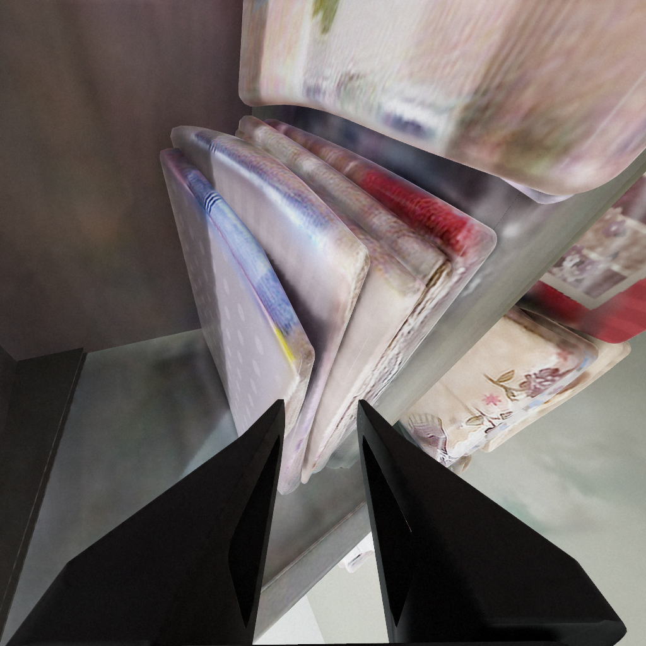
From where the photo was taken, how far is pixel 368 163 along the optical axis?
0.163 meters

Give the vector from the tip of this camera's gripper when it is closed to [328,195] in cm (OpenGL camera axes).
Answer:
(0.5, 12.2, -4.2)

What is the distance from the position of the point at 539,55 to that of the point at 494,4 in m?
0.022

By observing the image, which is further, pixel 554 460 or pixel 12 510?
pixel 554 460

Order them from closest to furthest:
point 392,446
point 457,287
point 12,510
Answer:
point 392,446 → point 457,287 → point 12,510

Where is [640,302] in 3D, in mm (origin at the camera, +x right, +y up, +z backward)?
(317, 20, -236)

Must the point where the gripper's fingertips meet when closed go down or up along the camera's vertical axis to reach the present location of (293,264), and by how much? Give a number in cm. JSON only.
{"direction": "up", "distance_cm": 7.5}

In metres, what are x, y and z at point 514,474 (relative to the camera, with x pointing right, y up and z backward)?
(0.463, -0.367, -0.574)

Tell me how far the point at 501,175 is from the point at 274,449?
0.128 meters

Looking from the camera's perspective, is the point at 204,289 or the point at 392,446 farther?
the point at 204,289

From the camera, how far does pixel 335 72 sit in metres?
0.116

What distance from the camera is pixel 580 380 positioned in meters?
0.305

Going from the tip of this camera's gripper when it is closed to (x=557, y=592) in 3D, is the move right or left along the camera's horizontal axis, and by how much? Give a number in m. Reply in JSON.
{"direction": "right", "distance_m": 0.033}

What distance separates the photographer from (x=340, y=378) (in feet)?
0.547

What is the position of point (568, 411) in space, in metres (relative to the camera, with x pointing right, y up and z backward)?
(0.481, -0.172, -0.464)

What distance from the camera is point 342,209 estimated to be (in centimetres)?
14.7

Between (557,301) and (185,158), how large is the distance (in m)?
0.418

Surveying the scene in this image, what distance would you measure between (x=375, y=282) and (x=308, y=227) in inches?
1.72

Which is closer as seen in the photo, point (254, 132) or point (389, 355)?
point (389, 355)

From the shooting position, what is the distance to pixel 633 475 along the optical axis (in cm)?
41.3

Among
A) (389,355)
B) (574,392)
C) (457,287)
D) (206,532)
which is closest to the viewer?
(206,532)

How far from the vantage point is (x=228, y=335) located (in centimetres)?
24.9

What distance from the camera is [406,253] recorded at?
127mm

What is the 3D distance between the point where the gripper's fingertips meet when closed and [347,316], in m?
0.050

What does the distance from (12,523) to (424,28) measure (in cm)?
51.2

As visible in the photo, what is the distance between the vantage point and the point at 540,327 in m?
0.272

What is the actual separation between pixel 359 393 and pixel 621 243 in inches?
11.71
